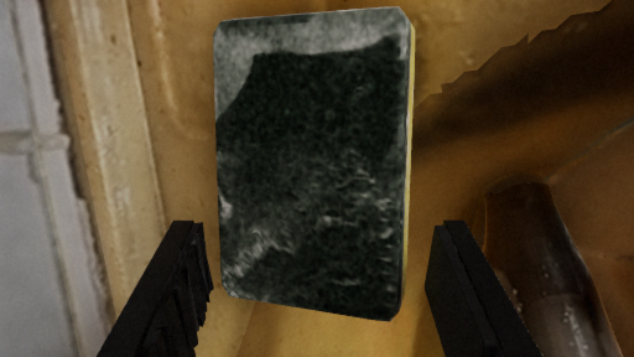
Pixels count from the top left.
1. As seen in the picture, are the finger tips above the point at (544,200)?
No.
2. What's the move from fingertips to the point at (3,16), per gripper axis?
The move is 4.4 inches to the left, 2.6 inches up and 2.0 inches forward.
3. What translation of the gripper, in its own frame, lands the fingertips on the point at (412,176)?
Measured from the fingertips in the end effector's frame, the point at (412,176) lies 1.8 inches to the right, 0.4 inches down and 2.9 inches forward.
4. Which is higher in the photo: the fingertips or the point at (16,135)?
In the photo, the point at (16,135) appears higher than the fingertips.
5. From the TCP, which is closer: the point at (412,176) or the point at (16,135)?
That would be the point at (412,176).
